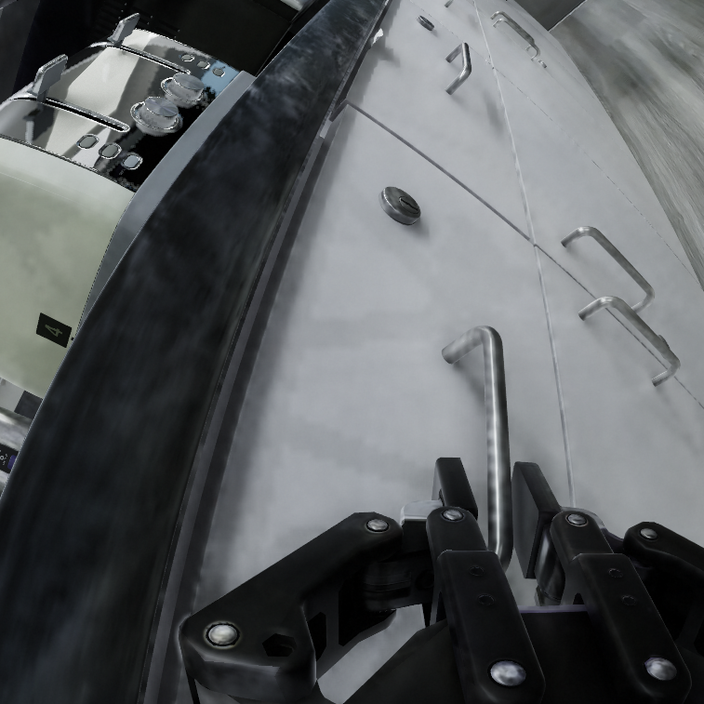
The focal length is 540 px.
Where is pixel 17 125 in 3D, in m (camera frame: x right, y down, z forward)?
(-0.215, -0.152, 0.284)

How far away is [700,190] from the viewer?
106.4 centimetres

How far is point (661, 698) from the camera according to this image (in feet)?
0.190

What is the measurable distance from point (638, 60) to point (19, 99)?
1.934 meters

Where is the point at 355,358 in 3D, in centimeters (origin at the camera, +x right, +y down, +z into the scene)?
(0.1, 0.2, 18.9)

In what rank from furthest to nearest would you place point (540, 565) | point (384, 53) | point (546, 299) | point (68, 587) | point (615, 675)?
point (384, 53) > point (546, 299) > point (540, 565) > point (68, 587) > point (615, 675)

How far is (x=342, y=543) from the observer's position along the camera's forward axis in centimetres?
10.8

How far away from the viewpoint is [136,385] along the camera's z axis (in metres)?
0.125

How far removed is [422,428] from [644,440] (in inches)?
8.11

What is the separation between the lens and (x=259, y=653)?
0.244 ft

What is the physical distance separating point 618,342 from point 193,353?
0.330 metres

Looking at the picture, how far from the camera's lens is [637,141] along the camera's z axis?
135.5 cm

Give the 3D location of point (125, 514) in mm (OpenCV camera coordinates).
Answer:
(-50, 34, 107)

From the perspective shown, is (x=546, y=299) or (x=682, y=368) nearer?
(x=546, y=299)

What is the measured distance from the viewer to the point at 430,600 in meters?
0.118

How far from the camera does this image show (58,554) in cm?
9.4

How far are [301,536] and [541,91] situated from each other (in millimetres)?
842

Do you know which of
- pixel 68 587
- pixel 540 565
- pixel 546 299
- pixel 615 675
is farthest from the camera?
pixel 546 299

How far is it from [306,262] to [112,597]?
13.7 cm

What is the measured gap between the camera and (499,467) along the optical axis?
15.9cm

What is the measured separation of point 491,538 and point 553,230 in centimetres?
32.0

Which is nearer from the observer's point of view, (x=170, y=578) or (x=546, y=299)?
(x=170, y=578)

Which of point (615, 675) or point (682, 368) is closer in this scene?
point (615, 675)
